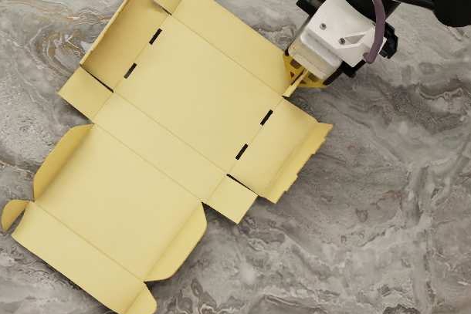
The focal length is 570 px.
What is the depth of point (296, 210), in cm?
61.9
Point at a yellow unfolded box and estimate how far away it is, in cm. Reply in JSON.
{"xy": [144, 168], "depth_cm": 59.6}
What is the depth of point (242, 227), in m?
0.61
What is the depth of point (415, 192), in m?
0.64
